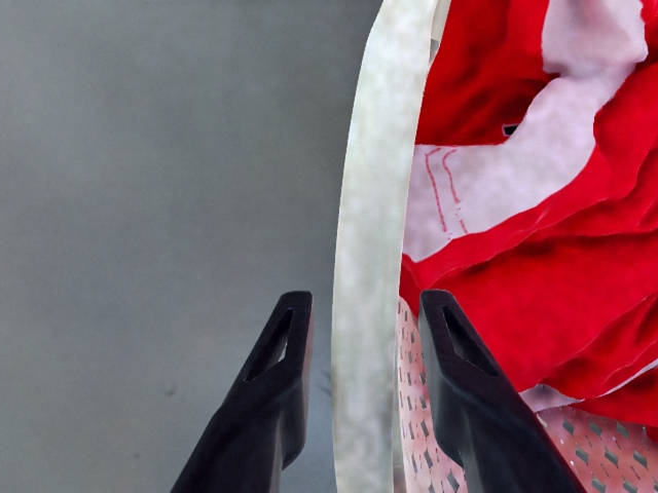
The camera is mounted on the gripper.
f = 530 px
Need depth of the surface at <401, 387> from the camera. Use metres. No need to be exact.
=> 0.18 metres
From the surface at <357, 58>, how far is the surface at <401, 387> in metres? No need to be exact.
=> 0.14 metres
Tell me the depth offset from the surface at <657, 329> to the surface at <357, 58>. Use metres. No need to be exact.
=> 0.05 metres
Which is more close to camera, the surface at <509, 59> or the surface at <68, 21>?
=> the surface at <509, 59>
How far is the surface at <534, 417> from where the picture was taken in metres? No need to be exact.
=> 0.07 metres
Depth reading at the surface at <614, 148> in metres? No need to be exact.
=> 0.14 metres
